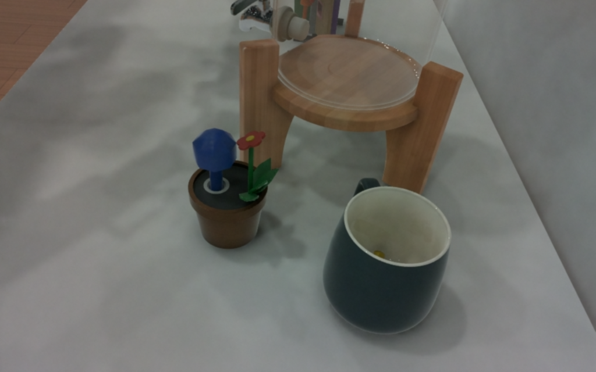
viewer distance to the blue faceted bulb @ (213,149) (mm)	363
estimated 3D distance, the pot @ (229,211) to the blue faceted bulb @ (213,149) (mm)	52
spatial distance the wooden dispenser stand @ (413,147) to the dark teal cup @ (408,254) (mm)	108
extra camera distance the wooden dispenser stand @ (413,147) compared to the pot @ (229,211) (mm)	74
the dark teal cup @ (408,254) range from camera (mm)	408
the spot at pixel (22,131) z-depth (mm)	516
